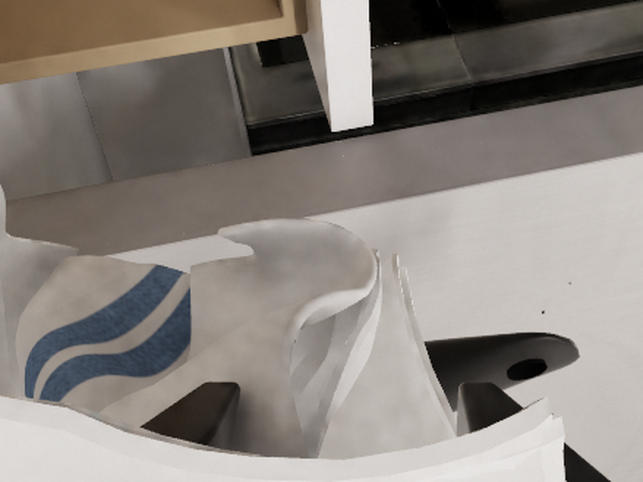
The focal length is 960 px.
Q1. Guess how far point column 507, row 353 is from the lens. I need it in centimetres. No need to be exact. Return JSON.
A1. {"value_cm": 31}

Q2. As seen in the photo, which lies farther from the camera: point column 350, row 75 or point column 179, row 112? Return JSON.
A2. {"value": "point column 179, row 112"}

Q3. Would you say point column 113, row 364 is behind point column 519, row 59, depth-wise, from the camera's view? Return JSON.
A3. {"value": false}

